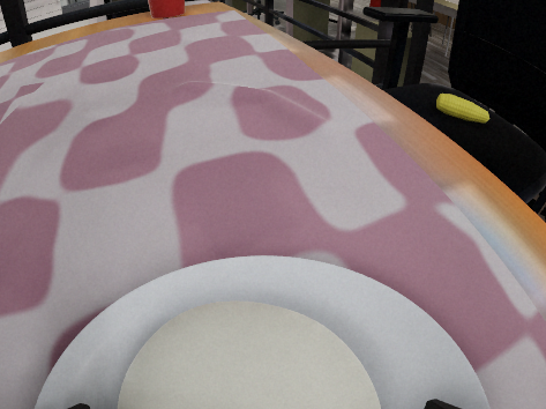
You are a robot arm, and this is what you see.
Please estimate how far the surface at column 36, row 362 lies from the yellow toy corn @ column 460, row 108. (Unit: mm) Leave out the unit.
925

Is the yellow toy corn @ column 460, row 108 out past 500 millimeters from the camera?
Yes

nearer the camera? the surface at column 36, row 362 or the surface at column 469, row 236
surface at column 36, row 362

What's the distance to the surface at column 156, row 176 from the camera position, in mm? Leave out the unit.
198

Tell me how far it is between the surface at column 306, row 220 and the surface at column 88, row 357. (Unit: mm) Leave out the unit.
121

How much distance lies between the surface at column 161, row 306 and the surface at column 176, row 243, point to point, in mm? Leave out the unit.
46

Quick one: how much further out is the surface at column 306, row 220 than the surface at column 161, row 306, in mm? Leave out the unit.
55

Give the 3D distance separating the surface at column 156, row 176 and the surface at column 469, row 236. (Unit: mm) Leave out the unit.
188

